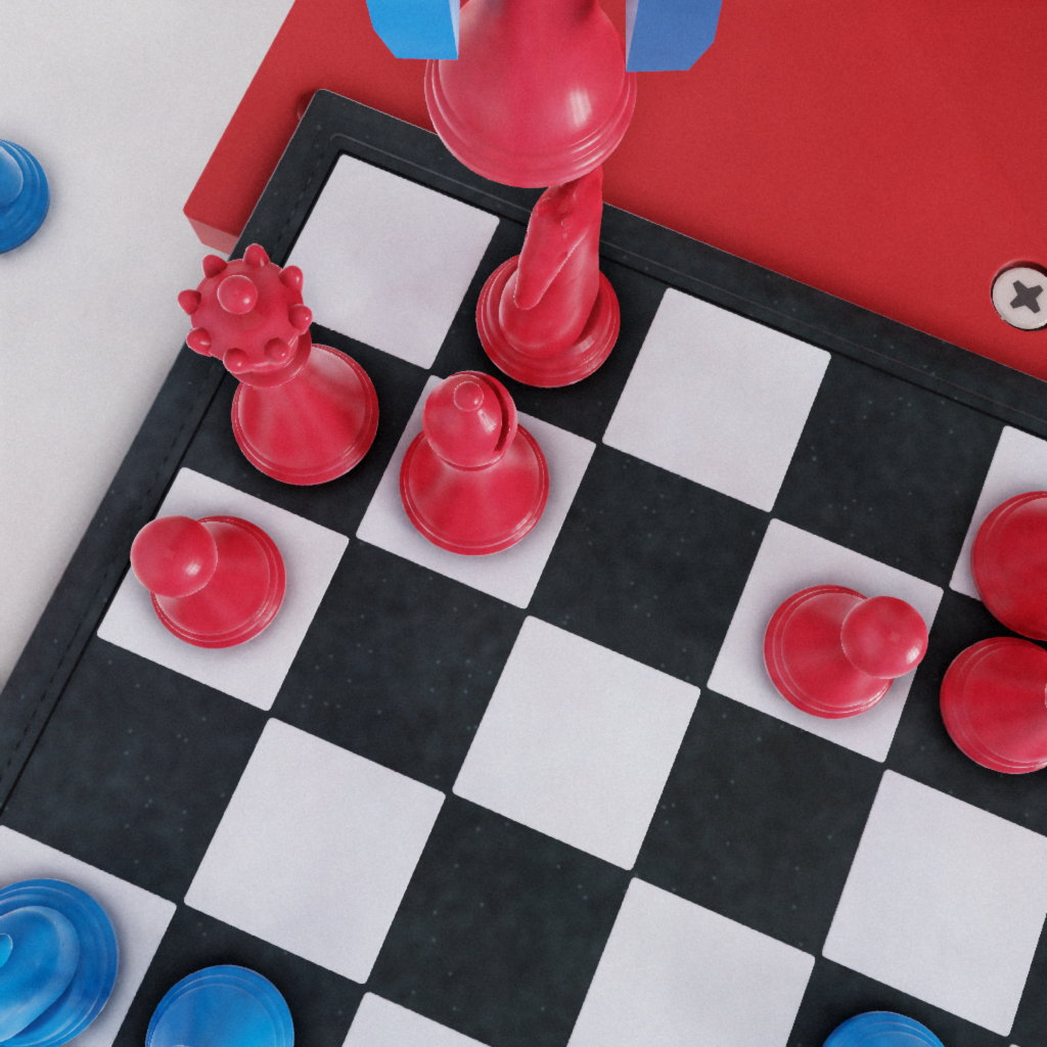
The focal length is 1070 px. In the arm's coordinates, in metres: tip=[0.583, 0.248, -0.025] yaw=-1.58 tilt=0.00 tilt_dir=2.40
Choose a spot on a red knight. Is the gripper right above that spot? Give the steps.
Red knight: at (558, 300)
Where the gripper would land: (438, 313)
Gap right in the image ≈ 0.014 m
Gap up in the image ≈ -0.005 m
Image right, in the arm's axes = (cos(yaw), sin(yaw)) = (cos(-1.58), sin(-1.58)) = (-0.009, -1.000)
Image up, in the arm's axes = (-sin(yaw), cos(yaw)) = (1.000, -0.009)
Move = gap right · image right + gap up · image up = 0.014 · (-0.009, -1.000) + (-0.005) · (1.000, -0.009) = (-0.005, -0.014) m
Target = tip + move = (0.583, 0.248) + (-0.005, -0.014) = (0.578, 0.234) m
Length of the move = √((-0.005)² + (-0.014)²) = 0.015 m
Lined up (within 0.02 m)? 0.015 < 0.02, so yes
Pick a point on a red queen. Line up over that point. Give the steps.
Red queen: at (330, 399)
Where the gripper would land: (438, 313)
Gap right in the image ≈ -0.010 m
Gap up in the image ≈ -0.015 m
Image right, in the arm's axes = (cos(yaw), sin(yaw)) = (cos(-1.58), sin(-1.58)) = (-0.009, -1.000)
Image up, in the arm's axes = (-sin(yaw), cos(yaw)) = (1.000, -0.009)
Move = gap right · image right + gap up · image up = -0.010 · (-0.009, -1.000) + (-0.015) · (1.000, -0.009) = (-0.015, 0.010) m
Target = tip + move = (0.583, 0.248) + (-0.015, 0.010) = (0.568, 0.258) m
Length of the move = √((-0.015)² + 0.010²) = 0.018 m
Lined up already (within 0.02 m)? 0.018 < 0.02, so yes
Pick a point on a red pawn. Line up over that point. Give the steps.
Red pawn: at (861, 647)
Where the gripper would land: (438, 313)
Gap right in the image ≈ 0.044 m
Gap up in the image ≈ -0.040 m
Image right, in the arm's axes = (cos(yaw), sin(yaw)) = (cos(-1.58), sin(-1.58)) = (-0.009, -1.000)
Image up, in the arm's axes = (-sin(yaw), cos(yaw)) = (1.000, -0.009)
Move = gap right · image right + gap up · image up = 0.044 · (-0.009, -1.000) + (-0.040) · (1.000, -0.009) = (-0.040, -0.044) m
Target = tip + move = (0.583, 0.248) + (-0.040, -0.044) = (0.543, 0.204) m
Length of the move = √((-0.040)² + (-0.044)²) = 0.059 m
Lined up already (within 0.02 m)? 0.059 ≥ 0.02, so no
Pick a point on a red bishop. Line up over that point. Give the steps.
Red bishop: at (450, 496)
Where the gripper would land: (438, 313)
Gap right in the image ≈ 0.004 m
Gap up in the image ≈ -0.025 m
Image right, in the arm's axes = (cos(yaw), sin(yaw)) = (cos(-1.58), sin(-1.58)) = (-0.009, -1.000)
Image up, in the arm's axes = (-sin(yaw), cos(yaw)) = (1.000, -0.009)
Move = gap right · image right + gap up · image up = 0.004 · (-0.009, -1.000) + (-0.025) · (1.000, -0.009) = (-0.025, -0.004) m
Target = tip + move = (0.583, 0.248) + (-0.025, -0.004) = (0.558, 0.244) m
Length of the move = √((-0.025)² + (-0.004)²) = 0.025 m
Lined up already (within 0.02 m)? 0.025 ≥ 0.02, so no
